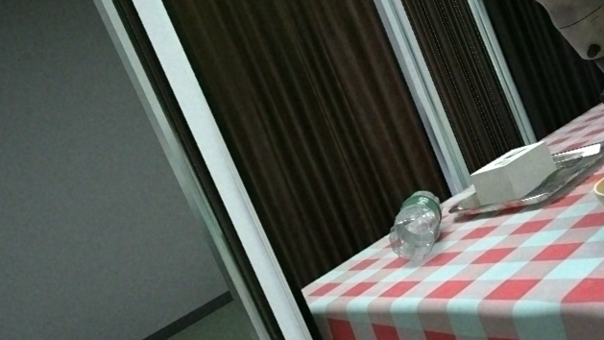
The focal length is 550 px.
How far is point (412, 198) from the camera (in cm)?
82.5
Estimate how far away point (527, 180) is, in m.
0.814
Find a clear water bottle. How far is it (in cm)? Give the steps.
Position in the image: (407, 244)
Edges: (397, 215), (438, 237)
Apparent size = √((438 - 397)² + (237 - 215)²) = 47 px
Physical size ≈ 6.2 cm
Distance from the camera = focal length × physical size / apparent size = 550 × 6.2 / 47 = 72.6 cm
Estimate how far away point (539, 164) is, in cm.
83.6
